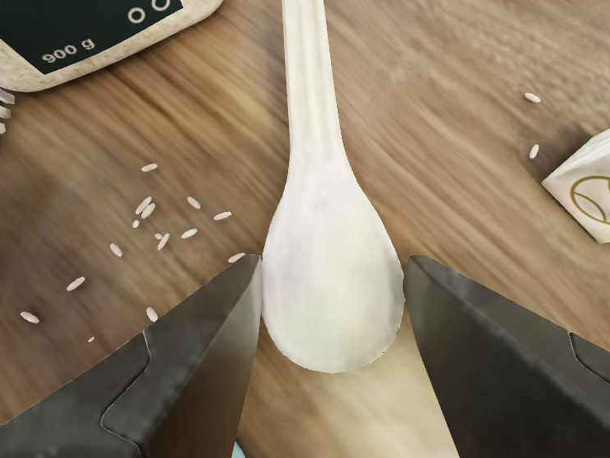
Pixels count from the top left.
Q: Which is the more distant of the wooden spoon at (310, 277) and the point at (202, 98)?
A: the point at (202, 98)
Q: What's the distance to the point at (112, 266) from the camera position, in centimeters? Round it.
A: 11 centimeters
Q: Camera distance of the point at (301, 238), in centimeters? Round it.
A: 9 centimeters
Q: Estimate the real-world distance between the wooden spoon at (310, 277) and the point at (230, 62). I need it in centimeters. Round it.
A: 10 centimeters
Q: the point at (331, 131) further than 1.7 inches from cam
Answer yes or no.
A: yes
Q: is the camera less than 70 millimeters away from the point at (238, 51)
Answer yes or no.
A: no
